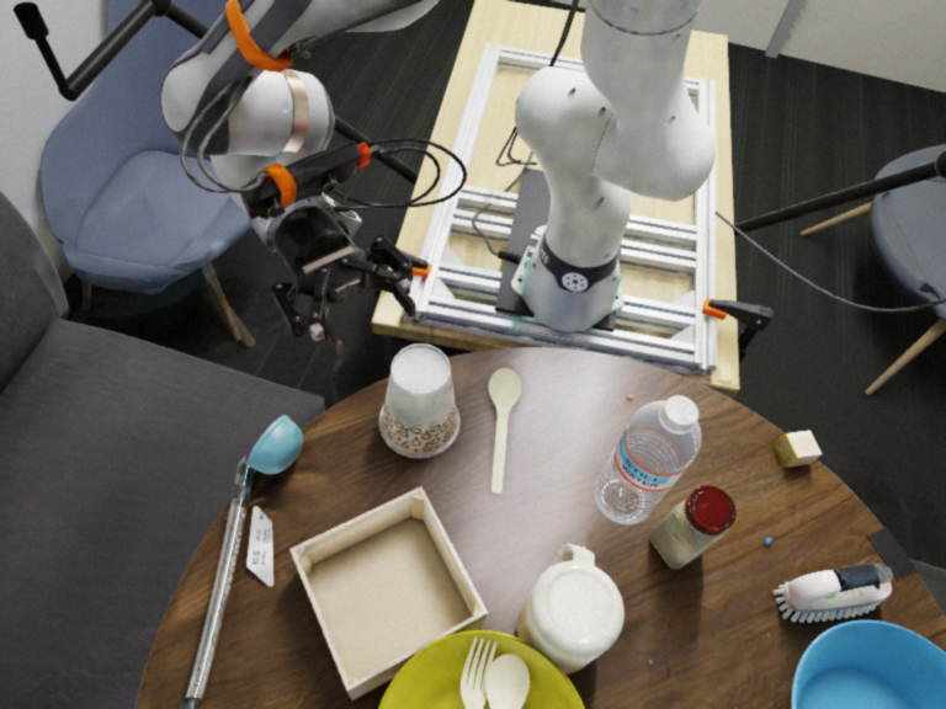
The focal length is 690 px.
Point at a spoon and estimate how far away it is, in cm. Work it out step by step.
Pixel: (508, 680)
Endpoints: (485, 681), (529, 681)
Size in the image = 529 - 485 = 44 px
Actual size ≈ 3.8 cm
Distance from the camera = focal length × actual size / size in the image = 690 × 3.8 / 44 = 59.6 cm
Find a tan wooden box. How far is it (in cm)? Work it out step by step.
Pixel: (399, 601)
Endpoints: (320, 625), (456, 553)
Size in the image = √((456 - 320)² + (625 - 553)²) = 154 px
Actual size ≈ 13.2 cm
Distance from the camera = focal length × actual size / size in the image = 690 × 13.2 / 154 = 59.1 cm
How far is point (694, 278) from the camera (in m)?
1.20
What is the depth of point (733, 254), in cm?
127.3
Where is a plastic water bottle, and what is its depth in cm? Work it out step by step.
Pixel: (643, 473)
Endpoints: (615, 445), (673, 483)
Size in the image = √((673 - 615)² + (483 - 445)²) = 69 px
Actual size ≈ 6.1 cm
Distance from the camera = focal length × actual size / size in the image = 690 × 6.1 / 69 = 61.0 cm
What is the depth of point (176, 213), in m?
1.80
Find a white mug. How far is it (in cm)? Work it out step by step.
Pixel: (588, 619)
Endpoints: (537, 581), (615, 640)
Size in the image = √((615 - 537)² + (640 - 581)²) = 98 px
Actual size ≈ 7.7 cm
Distance from the camera = focal length × actual size / size in the image = 690 × 7.7 / 98 = 54.2 cm
